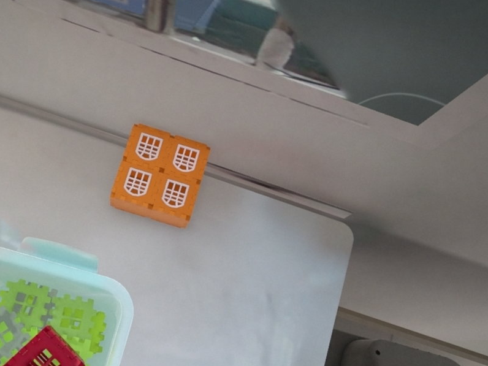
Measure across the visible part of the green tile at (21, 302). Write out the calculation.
Real span ~ 5.2 cm
Endpoints: (1, 297), (47, 310)
Apparent span = sqrt((47 - 1)**2 + (310 - 297)**2) = 48 px
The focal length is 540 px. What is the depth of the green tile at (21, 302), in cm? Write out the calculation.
Distance = focal length * real span / apparent span = 540 * 5.2 / 48 = 58.5 cm
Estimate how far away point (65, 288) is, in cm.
59.4
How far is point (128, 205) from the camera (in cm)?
65.0
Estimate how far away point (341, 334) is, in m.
1.179
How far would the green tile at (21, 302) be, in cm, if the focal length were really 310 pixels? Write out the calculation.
Distance = focal length * real span / apparent span = 310 * 5.2 / 48 = 33.6 cm
